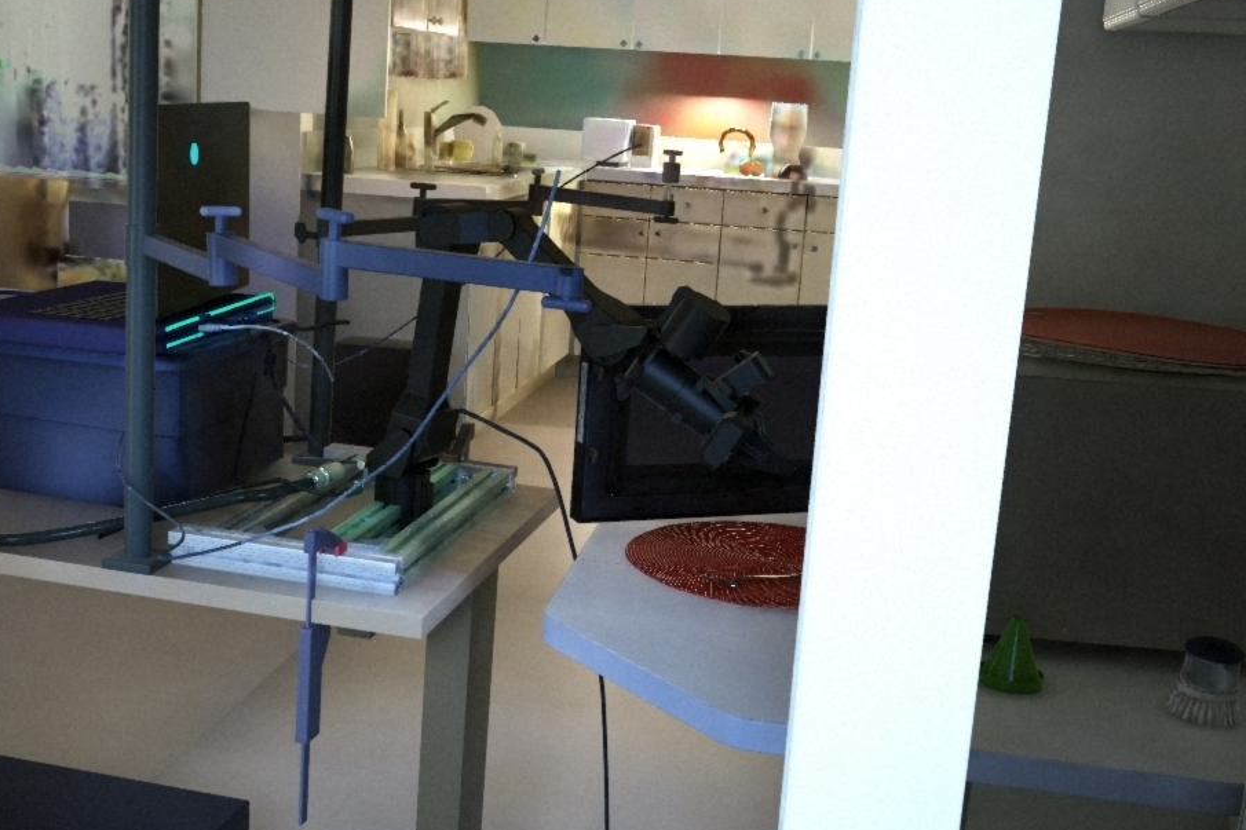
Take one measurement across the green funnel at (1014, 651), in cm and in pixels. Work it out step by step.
Actual size ≈ 7.8 cm
Opposite edges: (1009, 693), (1020, 616)
Size in the image = √((1020 - 1009)² + (693 - 616)²) = 78 px
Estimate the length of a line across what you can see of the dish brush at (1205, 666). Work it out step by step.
Actual size ≈ 8.7 cm
Opposite edges: (1202, 723), (1208, 636)
Size in the image = √((1208 - 1202)² + (723 - 636)²) = 87 px
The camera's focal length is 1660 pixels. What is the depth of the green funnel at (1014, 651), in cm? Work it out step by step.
Depth = focal length · actual size / size in the image = 1660 · 7.8 / 78 = 166.0 cm
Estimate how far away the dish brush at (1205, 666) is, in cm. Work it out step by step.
Depth = focal length · actual size / size in the image = 1660 · 8.7 / 87 = 166.0 cm
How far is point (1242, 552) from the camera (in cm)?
172.8
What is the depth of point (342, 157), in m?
2.285
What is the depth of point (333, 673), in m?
3.649
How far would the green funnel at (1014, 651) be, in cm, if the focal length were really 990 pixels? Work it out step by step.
Depth = focal length · actual size / size in the image = 990 · 7.8 / 78 = 99.0 cm
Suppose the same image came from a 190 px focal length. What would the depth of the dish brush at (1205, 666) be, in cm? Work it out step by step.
Depth = focal length · actual size / size in the image = 190 · 8.7 / 87 = 19.0 cm
